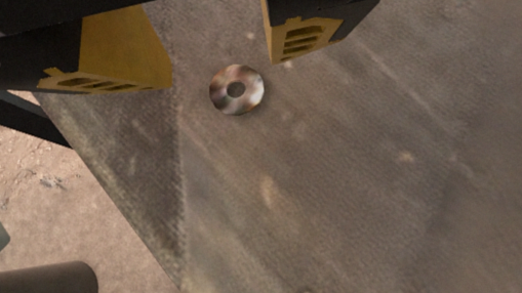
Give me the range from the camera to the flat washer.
Close to 173 mm.

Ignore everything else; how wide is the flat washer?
The flat washer: about 30 mm.

